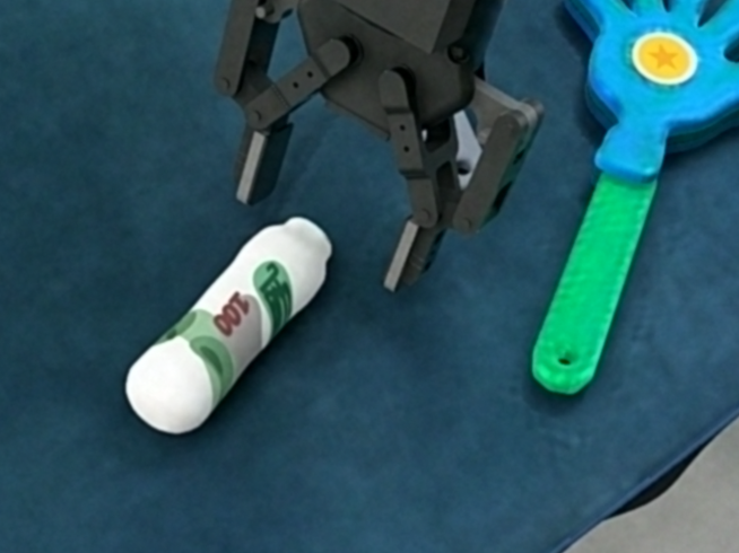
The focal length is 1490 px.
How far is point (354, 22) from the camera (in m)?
0.602
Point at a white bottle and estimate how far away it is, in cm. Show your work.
Pixel: (277, 277)
Edge pixels: (144, 420), (316, 225)
Size in pixels = √((316 − 144)² + (420 − 225)²) = 260 px
True size ≈ 11.2 cm
Depth = focal length × true size / size in pixels = 1490 × 11.2 / 260 = 64.2 cm
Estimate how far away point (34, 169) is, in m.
0.681
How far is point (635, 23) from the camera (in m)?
0.740
